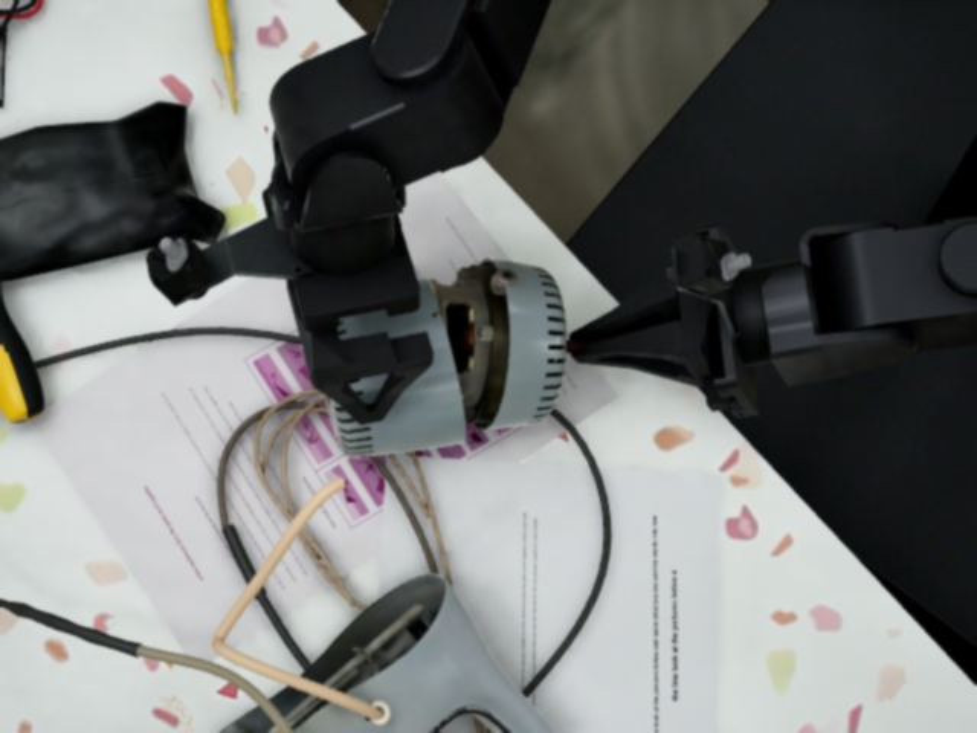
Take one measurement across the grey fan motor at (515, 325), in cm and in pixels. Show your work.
True size ≈ 9.6 cm
Edge pixels: (495, 259), (543, 418)
Size in pixels = sqrt((543 - 495)^2 + (418 - 259)^2) = 166 px
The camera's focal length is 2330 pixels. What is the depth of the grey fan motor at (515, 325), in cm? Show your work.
Depth = focal length * true size / size in pixels = 2330 * 9.6 / 166 = 134.7 cm
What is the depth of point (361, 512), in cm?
139.7
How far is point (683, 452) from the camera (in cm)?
142.3
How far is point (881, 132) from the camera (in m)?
2.043
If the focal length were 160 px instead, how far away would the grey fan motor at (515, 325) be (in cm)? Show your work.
Depth = focal length * true size / size in pixels = 160 * 9.6 / 166 = 9.3 cm
